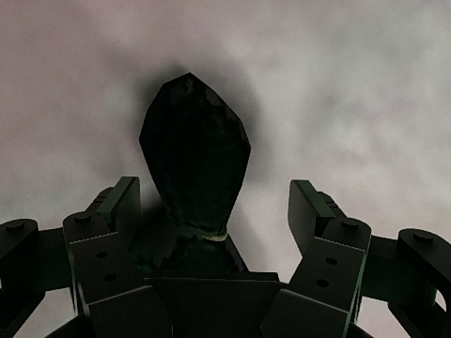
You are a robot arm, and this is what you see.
To get the tool pointing straight at the spot at (x=381, y=5), which way do I go and by how much? (in inches)
right: 2.9 in and up: 3.3 in
Estimate the left/right move needed to align the gripper with the spot at (x=394, y=114). (in inches)
right: 3.4 in
What is the forward (approach-axis) distance from the jaw tips to the spot at (x=394, y=114)? (in inches)
1.0 in
how far is the spot at (x=381, y=5) in front of gripper along the direction its pointing
(in inches)
0.9 in
In the wrist cam, what up/down offset separates the end effector's pointing axis from the spot at (x=394, y=114)? (in inches)
up: 1.3 in
